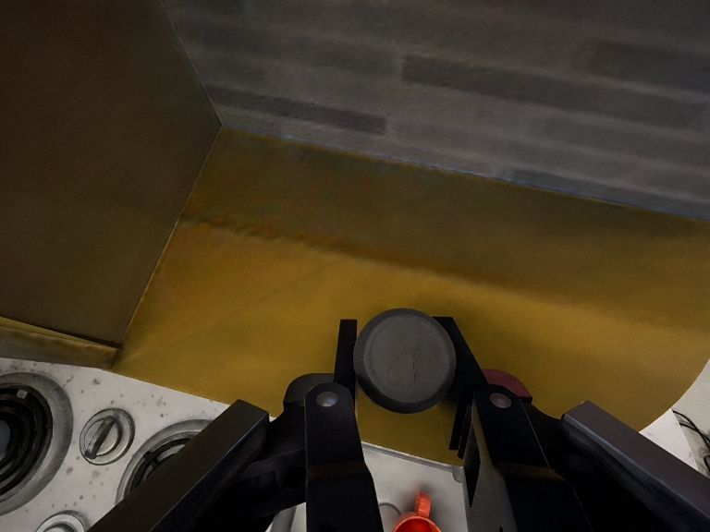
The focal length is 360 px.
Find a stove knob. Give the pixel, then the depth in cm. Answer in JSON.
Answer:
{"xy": [99, 439], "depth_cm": 35.0}

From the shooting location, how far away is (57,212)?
11.4 centimetres

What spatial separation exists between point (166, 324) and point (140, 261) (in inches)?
1.18

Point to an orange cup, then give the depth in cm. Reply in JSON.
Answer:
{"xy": [422, 503], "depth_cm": 37.0}

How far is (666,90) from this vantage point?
0.398ft

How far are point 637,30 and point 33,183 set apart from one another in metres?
0.18

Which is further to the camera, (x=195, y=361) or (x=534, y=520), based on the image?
(x=195, y=361)

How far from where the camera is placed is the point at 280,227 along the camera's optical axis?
0.17 meters

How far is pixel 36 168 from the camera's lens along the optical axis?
10.5 cm

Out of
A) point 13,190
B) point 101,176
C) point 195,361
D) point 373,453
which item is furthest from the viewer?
point 373,453

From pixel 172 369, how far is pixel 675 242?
0.775ft

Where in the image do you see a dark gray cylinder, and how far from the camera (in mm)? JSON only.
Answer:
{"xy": [400, 340], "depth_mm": 93}

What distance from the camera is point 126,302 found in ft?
0.51

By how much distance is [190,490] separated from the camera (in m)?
0.06

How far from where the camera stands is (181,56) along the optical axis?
6.07 inches

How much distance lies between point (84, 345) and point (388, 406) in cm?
12.0

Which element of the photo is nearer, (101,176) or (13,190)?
(13,190)

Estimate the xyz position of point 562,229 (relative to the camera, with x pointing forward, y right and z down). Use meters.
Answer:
(0.172, 0.100, -0.018)

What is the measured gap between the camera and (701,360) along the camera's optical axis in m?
0.15

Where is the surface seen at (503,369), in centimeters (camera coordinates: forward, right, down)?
(15.0, 6.2, 4.4)
